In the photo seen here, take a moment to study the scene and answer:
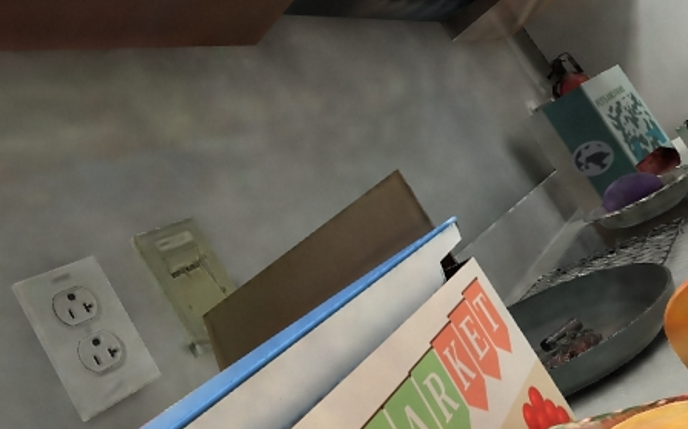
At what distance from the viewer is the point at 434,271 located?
0.211 metres

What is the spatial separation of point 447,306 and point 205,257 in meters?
0.321

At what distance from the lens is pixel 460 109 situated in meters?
1.179

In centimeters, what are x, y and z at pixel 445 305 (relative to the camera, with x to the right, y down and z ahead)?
(3.6, 3.4, 20.0)

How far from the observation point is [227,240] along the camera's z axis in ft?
1.702

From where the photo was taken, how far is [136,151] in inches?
19.32

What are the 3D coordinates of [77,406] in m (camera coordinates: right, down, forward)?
(-0.184, 0.133, 0.334)

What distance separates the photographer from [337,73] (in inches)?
34.15

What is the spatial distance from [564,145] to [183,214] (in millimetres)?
932

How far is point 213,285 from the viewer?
0.471 m

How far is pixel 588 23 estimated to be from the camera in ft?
5.579

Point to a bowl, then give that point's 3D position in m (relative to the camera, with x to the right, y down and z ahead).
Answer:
[674,177], at (0.492, -0.051, 0.903)

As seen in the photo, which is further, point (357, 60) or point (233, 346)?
point (357, 60)

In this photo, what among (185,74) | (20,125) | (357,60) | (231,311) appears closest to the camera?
(231,311)

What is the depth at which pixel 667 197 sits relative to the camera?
0.828m

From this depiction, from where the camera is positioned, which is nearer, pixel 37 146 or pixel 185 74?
pixel 37 146

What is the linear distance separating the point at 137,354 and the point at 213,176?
0.737 feet

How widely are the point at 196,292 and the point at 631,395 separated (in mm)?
341
